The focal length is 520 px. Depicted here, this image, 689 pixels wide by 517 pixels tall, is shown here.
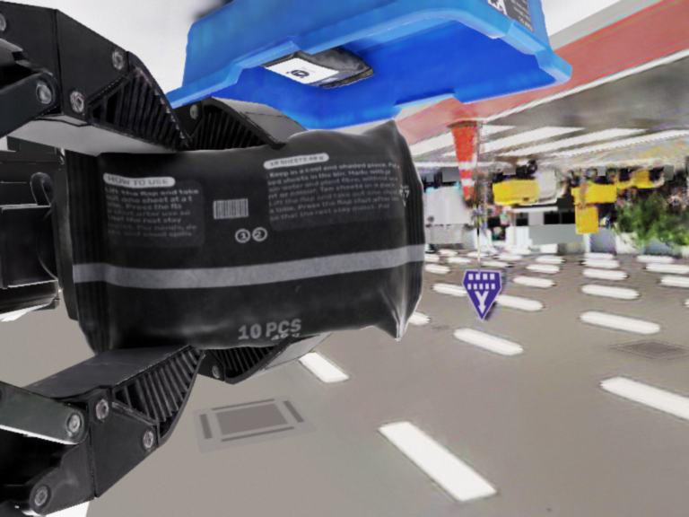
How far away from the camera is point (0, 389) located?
0.306 feet

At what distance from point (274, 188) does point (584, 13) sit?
0.488m

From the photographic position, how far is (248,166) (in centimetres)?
17.0

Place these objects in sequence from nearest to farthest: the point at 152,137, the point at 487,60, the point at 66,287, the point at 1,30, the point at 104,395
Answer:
the point at 1,30 < the point at 104,395 < the point at 152,137 < the point at 66,287 < the point at 487,60

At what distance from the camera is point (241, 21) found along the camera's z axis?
0.428 metres

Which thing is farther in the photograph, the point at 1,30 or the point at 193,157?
the point at 193,157

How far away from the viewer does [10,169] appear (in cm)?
35.9

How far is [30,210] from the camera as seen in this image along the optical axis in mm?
279

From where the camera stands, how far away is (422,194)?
0.204 metres

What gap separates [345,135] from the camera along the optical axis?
0.611ft

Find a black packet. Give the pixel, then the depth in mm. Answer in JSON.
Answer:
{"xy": [152, 239], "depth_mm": 164}

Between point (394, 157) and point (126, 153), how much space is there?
3.61 inches

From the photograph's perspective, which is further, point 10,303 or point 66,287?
point 10,303

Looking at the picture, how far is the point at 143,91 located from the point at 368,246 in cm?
8.6

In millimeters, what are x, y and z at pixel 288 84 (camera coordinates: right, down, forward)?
(-65, -202, 601)

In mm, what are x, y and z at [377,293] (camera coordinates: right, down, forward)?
(12, 13, 183)

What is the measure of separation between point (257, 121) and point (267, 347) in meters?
0.082

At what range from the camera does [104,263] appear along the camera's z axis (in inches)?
6.87
